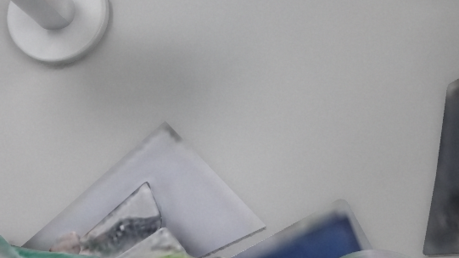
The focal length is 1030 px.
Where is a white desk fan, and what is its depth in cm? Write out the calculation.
Position in the image: (39, 2)
Endpoints: (7, 11), (108, 11)
Size in the image = 108 - 7 = 101 px
Actual size: about 7.2 cm
Distance = focal length * actual size / size in the image = 1030 * 7.2 / 101 = 73.4 cm
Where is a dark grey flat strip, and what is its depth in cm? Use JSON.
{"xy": [447, 230], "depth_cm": 66.0}
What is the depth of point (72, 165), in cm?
70.2
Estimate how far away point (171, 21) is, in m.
0.718
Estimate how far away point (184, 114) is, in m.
0.701
